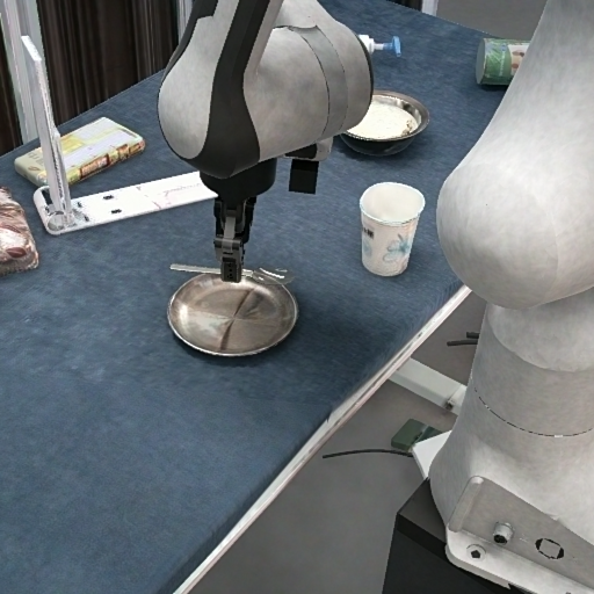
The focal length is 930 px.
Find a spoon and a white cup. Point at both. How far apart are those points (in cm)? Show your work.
Spoon: at (262, 274), depth ≈ 99.9 cm
White cup: at (392, 208), depth ≈ 107.3 cm
Gap in the image plane ≈ 16.6 cm
Depth gap = 107.3 - 99.9 = 7.4 cm
Distance = sqrt(gap in the image plane^2 + depth gap^2) = sqrt(16.6^2 + 7.4^2) = 18.2 cm
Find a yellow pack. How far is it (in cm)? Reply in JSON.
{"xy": [87, 154], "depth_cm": 119.1}
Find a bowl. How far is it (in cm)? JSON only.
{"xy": [370, 149], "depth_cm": 123.1}
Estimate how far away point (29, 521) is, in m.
0.80
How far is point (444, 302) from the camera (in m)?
1.07
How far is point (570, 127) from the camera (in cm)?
51.1
